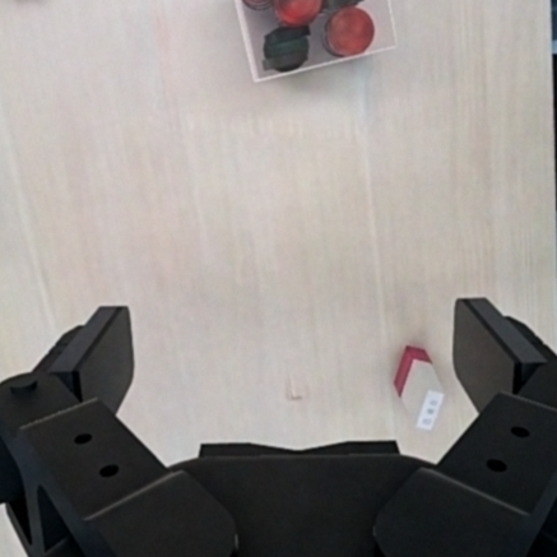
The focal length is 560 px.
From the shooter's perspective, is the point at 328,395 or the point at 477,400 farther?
the point at 328,395

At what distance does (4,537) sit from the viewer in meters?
0.56

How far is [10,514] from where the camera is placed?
107 millimetres

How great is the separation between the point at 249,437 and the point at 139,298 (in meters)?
0.16

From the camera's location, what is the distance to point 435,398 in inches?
17.36

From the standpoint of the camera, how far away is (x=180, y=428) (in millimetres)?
525

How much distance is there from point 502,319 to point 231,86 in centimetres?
33.7

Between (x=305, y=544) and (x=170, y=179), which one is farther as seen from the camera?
(x=170, y=179)

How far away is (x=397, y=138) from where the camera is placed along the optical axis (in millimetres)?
432

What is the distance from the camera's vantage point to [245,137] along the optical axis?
1.411ft

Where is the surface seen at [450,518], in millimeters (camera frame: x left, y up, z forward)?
(-18, -25, 64)

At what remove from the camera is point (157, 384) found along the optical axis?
1.667 feet

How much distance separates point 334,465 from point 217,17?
387 millimetres

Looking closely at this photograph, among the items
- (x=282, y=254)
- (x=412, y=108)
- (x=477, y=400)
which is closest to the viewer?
(x=477, y=400)

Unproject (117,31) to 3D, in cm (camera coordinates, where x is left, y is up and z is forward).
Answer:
(12.2, 18.8, 39.9)

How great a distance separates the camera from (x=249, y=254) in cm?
46.6

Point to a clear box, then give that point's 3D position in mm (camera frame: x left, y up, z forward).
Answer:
(305,21), at (-15, 144, 295)

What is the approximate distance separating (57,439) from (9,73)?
41.3 cm
